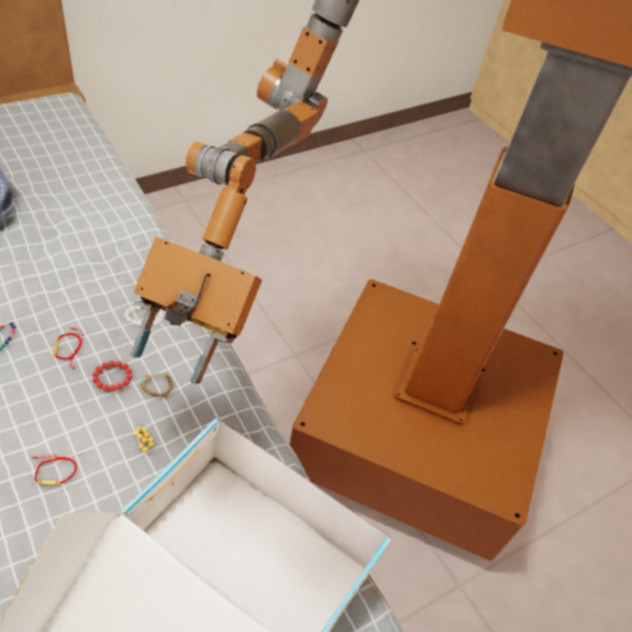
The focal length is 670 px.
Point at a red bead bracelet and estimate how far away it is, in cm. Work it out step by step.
Position in the image: (104, 366)
Edges: (92, 375), (132, 375)
Size in the image = 132 - 92 = 40 px
True size: about 7.7 cm
Distance = focal length * true size / size in the image = 670 * 7.7 / 40 = 129.0 cm
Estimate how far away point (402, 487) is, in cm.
156.4
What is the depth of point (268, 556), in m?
1.10
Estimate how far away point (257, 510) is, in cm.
115.9
